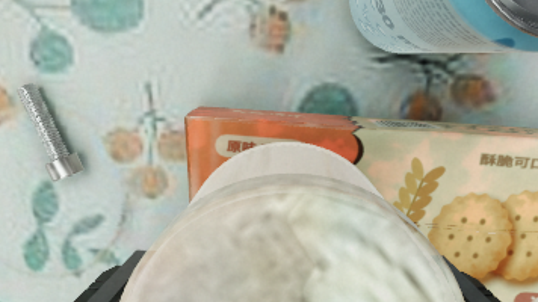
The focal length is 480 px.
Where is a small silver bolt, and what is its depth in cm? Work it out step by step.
Position in the image: (65, 165)
Edges: (23, 84), (69, 176)
Size in the image = √((69 - 23)² + (176 - 84)²) = 103 px
Physical size ≈ 5.1 cm
Distance = focal length · physical size / size in the image = 480 · 5.1 / 103 = 23.8 cm
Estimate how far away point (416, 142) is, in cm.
21.4
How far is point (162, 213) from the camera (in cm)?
26.8
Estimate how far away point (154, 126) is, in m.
0.26
